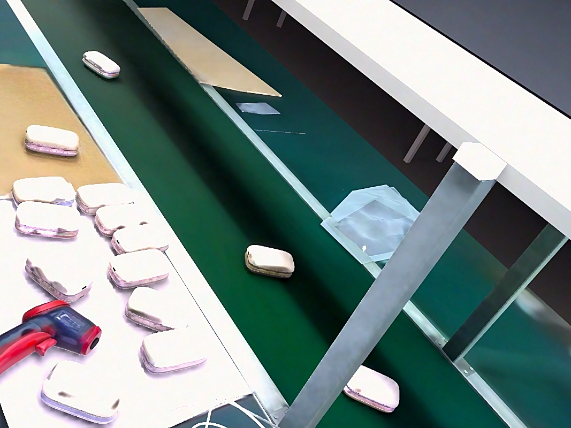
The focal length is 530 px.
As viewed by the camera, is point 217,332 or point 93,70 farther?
point 93,70

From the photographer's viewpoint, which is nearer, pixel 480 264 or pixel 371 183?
pixel 480 264

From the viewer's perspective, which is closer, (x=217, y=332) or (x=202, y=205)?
(x=217, y=332)

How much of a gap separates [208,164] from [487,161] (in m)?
0.86

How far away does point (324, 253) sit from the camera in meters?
1.16

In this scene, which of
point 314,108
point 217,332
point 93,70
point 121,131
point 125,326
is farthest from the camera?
point 314,108

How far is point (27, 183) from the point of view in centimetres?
88.7

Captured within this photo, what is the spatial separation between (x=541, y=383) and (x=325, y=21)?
877mm

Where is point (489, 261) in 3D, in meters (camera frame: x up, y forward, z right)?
(-0.130, 1.437, 0.560)

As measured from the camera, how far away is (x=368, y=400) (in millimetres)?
843

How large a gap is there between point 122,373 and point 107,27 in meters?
1.29

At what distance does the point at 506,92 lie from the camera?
2.574ft

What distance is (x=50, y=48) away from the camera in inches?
54.85

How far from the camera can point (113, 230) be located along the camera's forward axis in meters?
0.91

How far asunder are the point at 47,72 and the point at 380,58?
959 millimetres

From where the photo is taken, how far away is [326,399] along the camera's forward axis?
67.5 centimetres

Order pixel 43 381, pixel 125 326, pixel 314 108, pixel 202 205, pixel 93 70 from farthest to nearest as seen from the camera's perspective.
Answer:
pixel 314 108 > pixel 93 70 > pixel 202 205 > pixel 125 326 > pixel 43 381

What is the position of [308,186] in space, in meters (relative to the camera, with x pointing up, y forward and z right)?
(0.071, 1.364, 0.060)

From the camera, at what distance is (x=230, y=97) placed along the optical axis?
63.66 inches

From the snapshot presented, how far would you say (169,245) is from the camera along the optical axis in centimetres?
97.0

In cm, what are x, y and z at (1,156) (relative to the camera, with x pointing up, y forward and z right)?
(10.5, 97.7, -51.9)

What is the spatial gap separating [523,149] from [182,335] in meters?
0.52

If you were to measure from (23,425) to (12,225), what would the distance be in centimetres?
35.6
